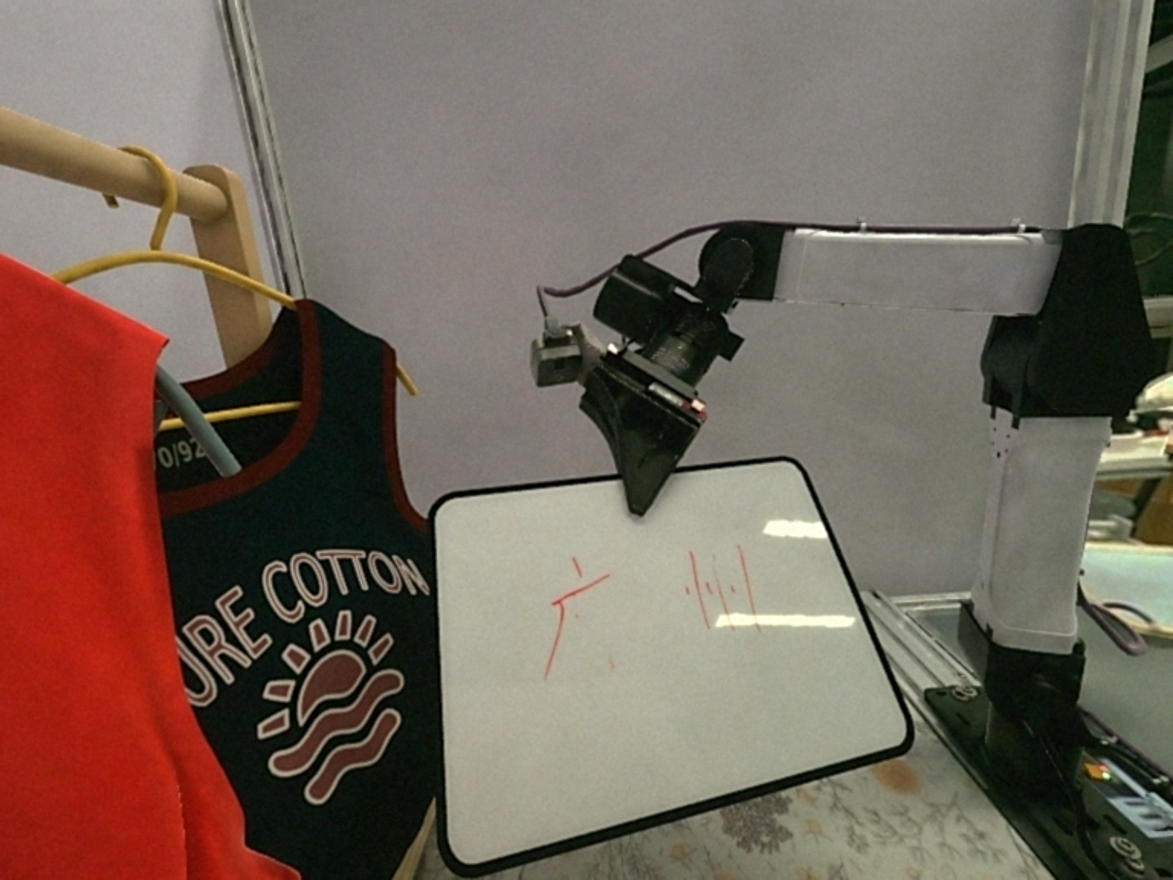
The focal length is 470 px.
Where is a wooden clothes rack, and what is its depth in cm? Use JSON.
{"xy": [28, 135], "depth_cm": 25.0}
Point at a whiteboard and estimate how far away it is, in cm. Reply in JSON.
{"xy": [610, 706], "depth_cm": 28.8}
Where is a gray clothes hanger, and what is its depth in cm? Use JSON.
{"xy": [229, 465], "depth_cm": 22.0}
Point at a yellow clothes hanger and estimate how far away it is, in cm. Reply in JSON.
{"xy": [67, 275], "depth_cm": 29.4}
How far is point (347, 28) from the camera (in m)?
0.60
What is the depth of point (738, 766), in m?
0.28
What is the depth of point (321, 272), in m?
0.67
